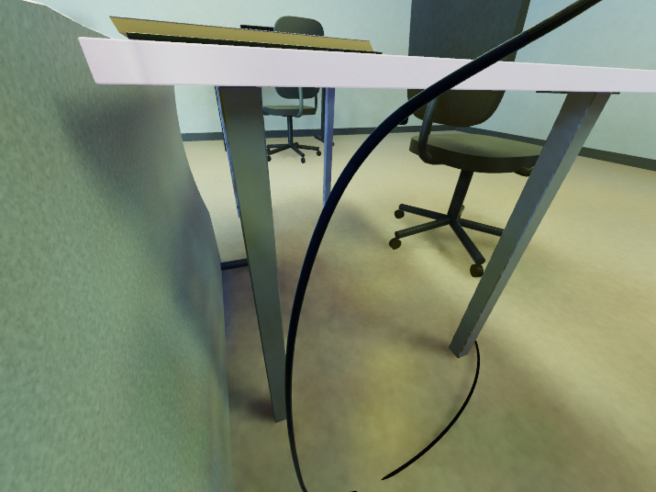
**Question:** Please report the distance between the lens and the spot at (425,318). Use a full sentence.
**Answer:** The distance from the camera to the spot at (425,318) is 0.905 m.

**Question:** Please estimate how far the spot at (439,352) lies from the spot at (446,84). Use a full sentence.
**Answer:** The straight-line distance between the spot at (439,352) and the spot at (446,84) is 0.820 m.

**Question:** How distant is the spot at (425,318) from the spot at (60,140)? Use a full sentence.
**Answer:** The distance of the spot at (60,140) from the spot at (425,318) is about 0.959 m.

**Question:** Tell me the distance from the camera to the spot at (76,313). Use a full sentence.
**Answer:** The scene depth at the spot at (76,313) is 0.185 m.

**Question:** checking depth order, the spot at (296,210) or the spot at (569,464) nearer the camera? Use a full sentence.
**Answer:** When the spot at (296,210) and the spot at (569,464) are compared by distance to the camera, the closer is the spot at (569,464).

